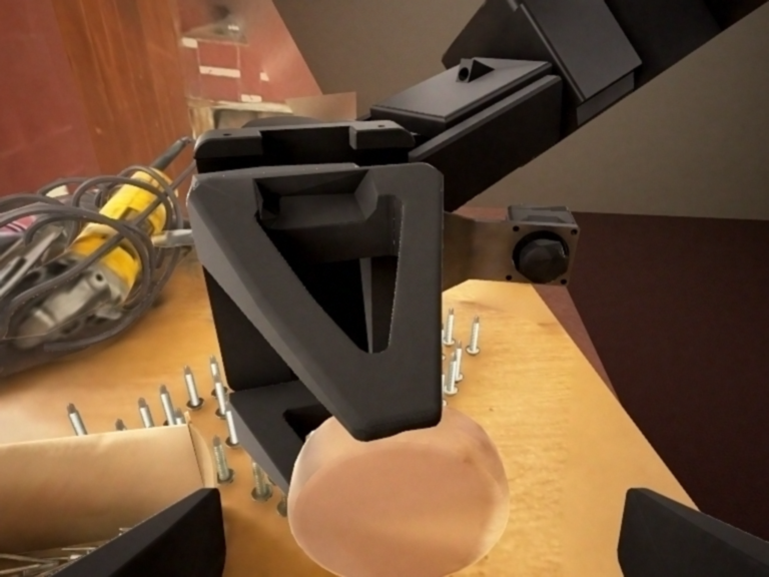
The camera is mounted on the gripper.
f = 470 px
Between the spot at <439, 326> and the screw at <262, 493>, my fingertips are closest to the spot at <439, 326>.
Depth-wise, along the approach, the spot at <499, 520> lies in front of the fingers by 6 mm.
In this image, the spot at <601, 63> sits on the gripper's right.
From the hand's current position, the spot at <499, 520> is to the right.
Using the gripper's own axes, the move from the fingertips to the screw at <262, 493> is 85 mm left, 153 mm down and 196 mm forward.
